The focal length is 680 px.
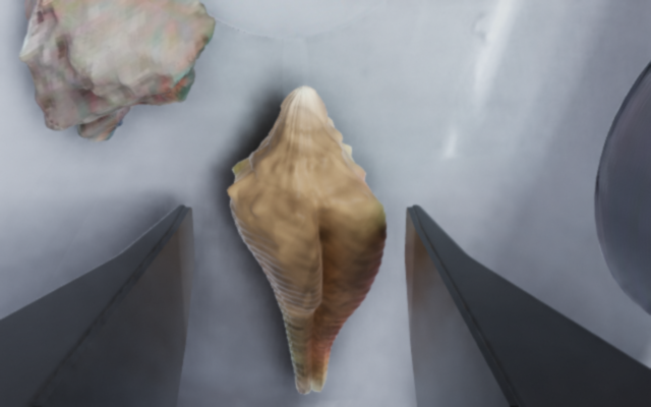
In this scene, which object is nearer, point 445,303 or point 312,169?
point 445,303

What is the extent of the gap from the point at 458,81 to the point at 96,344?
103 mm

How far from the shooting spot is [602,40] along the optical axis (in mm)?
143

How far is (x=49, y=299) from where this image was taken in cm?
9.7

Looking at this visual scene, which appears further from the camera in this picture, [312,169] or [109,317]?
[312,169]

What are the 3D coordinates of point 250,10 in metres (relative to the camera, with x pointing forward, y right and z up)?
(0.140, -0.015, 0.039)

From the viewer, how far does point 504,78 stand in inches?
6.21

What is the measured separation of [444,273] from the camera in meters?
0.107

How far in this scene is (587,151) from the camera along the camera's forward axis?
0.142m

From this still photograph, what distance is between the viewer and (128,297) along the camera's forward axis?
10.1cm

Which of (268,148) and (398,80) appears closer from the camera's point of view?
(268,148)

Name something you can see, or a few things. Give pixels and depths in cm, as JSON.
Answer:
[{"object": "brown seashell", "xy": [285, 213], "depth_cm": 12.9}]

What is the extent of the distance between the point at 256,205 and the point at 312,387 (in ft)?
0.221

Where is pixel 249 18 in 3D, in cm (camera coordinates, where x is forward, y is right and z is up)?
(14.0, -1.6, 3.8)

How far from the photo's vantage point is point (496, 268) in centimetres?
16.3

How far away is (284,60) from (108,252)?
59mm

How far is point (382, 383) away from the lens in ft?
0.612

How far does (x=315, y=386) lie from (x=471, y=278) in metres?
0.083
